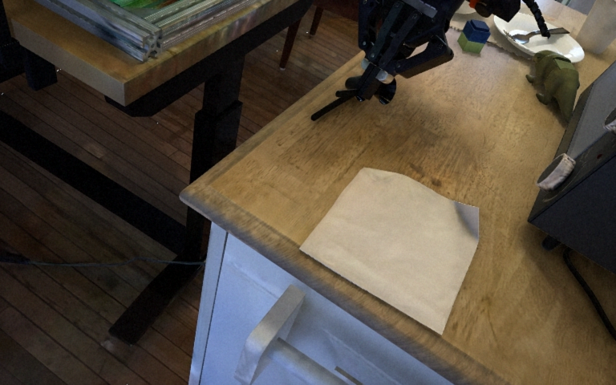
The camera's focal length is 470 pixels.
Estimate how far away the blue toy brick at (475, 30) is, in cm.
78.3
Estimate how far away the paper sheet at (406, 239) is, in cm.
46.1
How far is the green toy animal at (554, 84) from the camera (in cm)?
73.3
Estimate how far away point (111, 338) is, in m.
1.237
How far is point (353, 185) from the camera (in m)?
0.502
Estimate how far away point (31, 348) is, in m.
1.174
